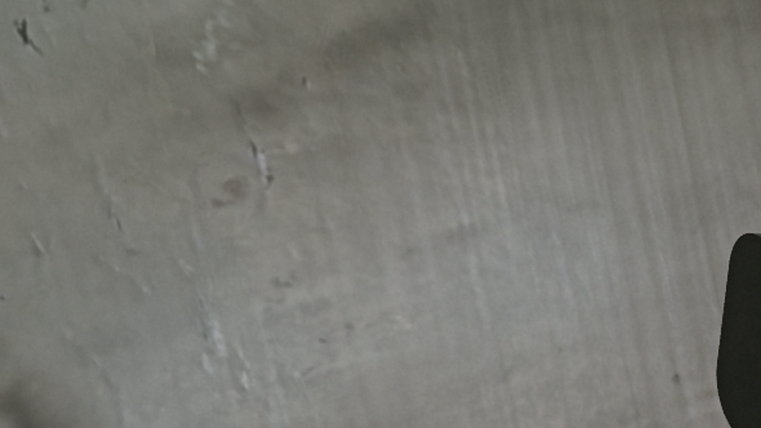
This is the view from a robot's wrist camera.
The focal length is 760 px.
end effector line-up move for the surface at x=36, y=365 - left: 3.7 inches, down: 3.4 inches
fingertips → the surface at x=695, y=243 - 6.3 inches
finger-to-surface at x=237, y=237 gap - 5.5 inches
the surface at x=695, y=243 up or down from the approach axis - down
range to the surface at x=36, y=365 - 9.2 inches
